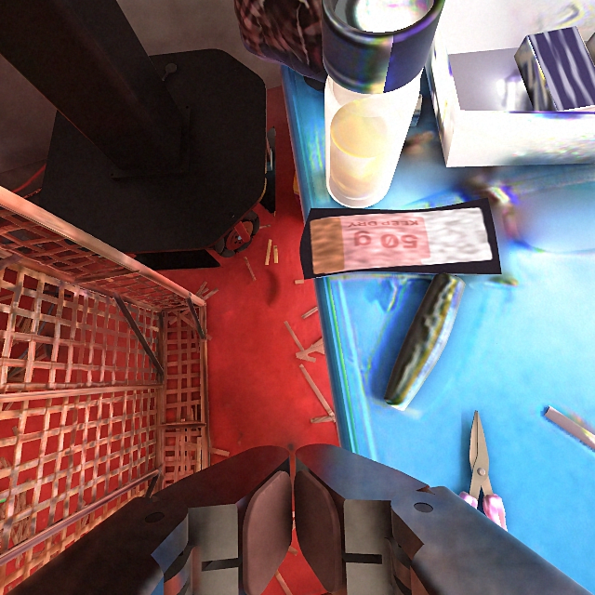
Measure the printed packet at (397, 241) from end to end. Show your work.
True size ≈ 21.0 cm
Endpoints: (299, 248), (496, 235)
Size in the image = sqrt((496 - 299)^2 + (248 - 235)^2) = 197 px
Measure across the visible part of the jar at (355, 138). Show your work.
True size ≈ 7.3 cm
Endpoints: (325, 138), (405, 138)
Size in the image = 405 - 325 = 80 px
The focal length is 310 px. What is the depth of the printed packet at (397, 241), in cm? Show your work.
Depth = focal length * true size / size in the image = 310 * 21.0 / 197 = 33.0 cm
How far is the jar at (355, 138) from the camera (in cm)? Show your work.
Depth = focal length * true size / size in the image = 310 * 7.3 / 80 = 28.3 cm
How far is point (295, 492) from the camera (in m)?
0.121
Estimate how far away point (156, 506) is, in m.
0.091
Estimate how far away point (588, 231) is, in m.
0.343
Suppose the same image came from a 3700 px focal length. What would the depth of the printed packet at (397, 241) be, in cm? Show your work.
Depth = focal length * true size / size in the image = 3700 * 21.0 / 197 = 394.4 cm
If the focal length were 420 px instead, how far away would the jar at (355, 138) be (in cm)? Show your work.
Depth = focal length * true size / size in the image = 420 * 7.3 / 80 = 38.3 cm
